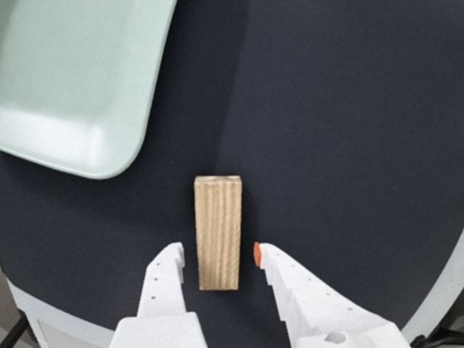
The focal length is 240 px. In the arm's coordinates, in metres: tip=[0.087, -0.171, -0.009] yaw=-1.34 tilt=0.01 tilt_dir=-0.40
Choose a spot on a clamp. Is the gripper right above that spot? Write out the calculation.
Clamp: pixel (418, 344)
Going straight down, the gripper lands at: (224, 242)
Gap right in the picture ≈ 0.249 m
Gap up in the picture ≈ -0.194 m
Picture right, in the arm's axes = (cos(yaw), sin(yaw)) = (cos(-1.34), sin(-1.34)) = (0.229, -0.973)
Picture up, in the arm's axes = (-sin(yaw), cos(yaw)) = (0.973, 0.229)
Move = gap right × picture right + gap up × picture up = 0.249 × (0.229, -0.973) + (-0.194) × (0.973, 0.229) = (-0.132, -0.287) m
Target = tip + move = (0.087, -0.171) + (-0.132, -0.287) = (-0.045, -0.458) m
Length of the move = √((-0.132)² + (-0.287)²) = 0.316 m
Lined up (within 0.02 m)? 0.316 ≥ 0.02, so no
